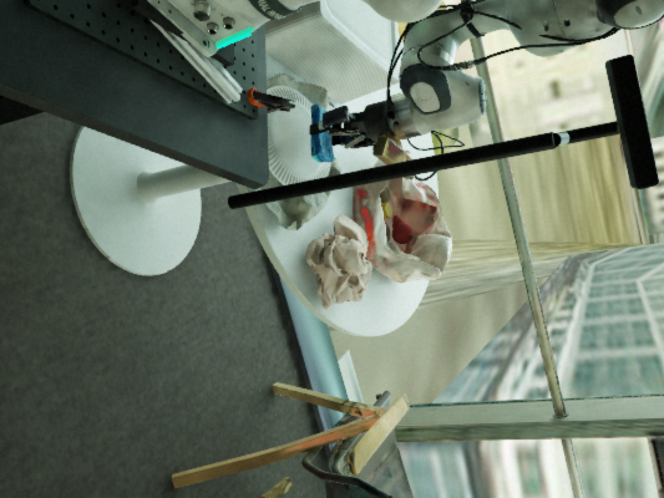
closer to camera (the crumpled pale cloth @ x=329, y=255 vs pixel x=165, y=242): the crumpled pale cloth @ x=329, y=255
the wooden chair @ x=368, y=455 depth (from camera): 203 centimeters
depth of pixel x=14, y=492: 174 centimeters
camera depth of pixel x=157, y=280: 223 centimeters
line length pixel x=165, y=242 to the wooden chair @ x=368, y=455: 88 centimeters
